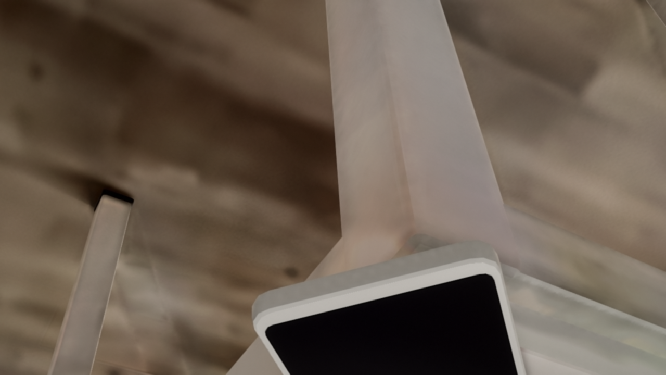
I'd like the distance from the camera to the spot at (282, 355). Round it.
24 centimeters

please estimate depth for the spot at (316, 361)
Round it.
24 centimeters

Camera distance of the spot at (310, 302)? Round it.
22 centimeters

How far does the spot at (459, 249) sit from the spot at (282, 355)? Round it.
7 centimeters

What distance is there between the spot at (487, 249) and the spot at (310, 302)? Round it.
6 centimeters

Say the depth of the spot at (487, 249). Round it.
21 centimeters

